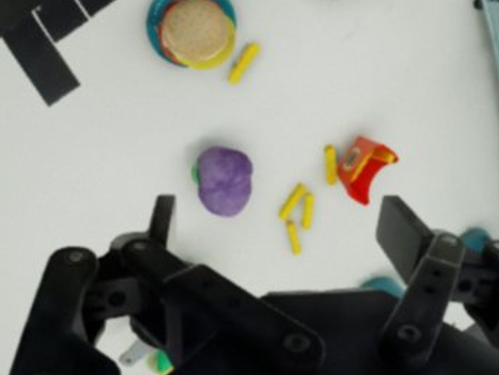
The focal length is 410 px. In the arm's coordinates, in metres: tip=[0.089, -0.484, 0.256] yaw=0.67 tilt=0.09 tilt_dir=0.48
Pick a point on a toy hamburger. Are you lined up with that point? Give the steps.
Toy hamburger: at (203, 22)
Going straight down, the gripper lands at: (208, 79)
Offset right in the image: about -0.012 m
Offset up in the image: about 0.070 m
Image right, in the arm's axes = (cos(yaw), sin(yaw)) = (cos(0.67), sin(0.67)) = (0.784, 0.621)
Image up, in the arm's axes = (-sin(yaw), cos(yaw)) = (-0.621, 0.784)
Move = offset right * image right + offset up * image up = -0.012 * (0.784, 0.621) + 0.070 * (-0.621, 0.784) = (-0.053, 0.047) m
Target = tip + move = (0.089, -0.484) + (-0.053, 0.047) = (0.036, -0.437) m
Distance to move = sqrt((-0.053)^2 + 0.047^2) = 0.071 m
Lined up (within 0.02 m)? 0.071 >= 0.02, so no
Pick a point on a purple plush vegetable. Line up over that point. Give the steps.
Purple plush vegetable: at (225, 188)
Going straight down, the gripper lands at: (208, 79)
Offset right in the image: about 0.014 m
Offset up in the image: about -0.112 m
Image right, in the arm's axes = (cos(yaw), sin(yaw)) = (cos(0.67), sin(0.67)) = (0.784, 0.621)
Image up, in the arm's axes = (-sin(yaw), cos(yaw)) = (-0.621, 0.784)
Move = offset right * image right + offset up * image up = 0.014 * (0.784, 0.621) + (-0.112) * (-0.621, 0.784) = (0.081, -0.079) m
Target = tip + move = (0.089, -0.484) + (0.081, -0.079) = (0.170, -0.563) m
Distance to move = sqrt(0.081^2 + (-0.079)^2) = 0.113 m
Lined up before the move (within 0.02 m)? 0.113 >= 0.02, so no
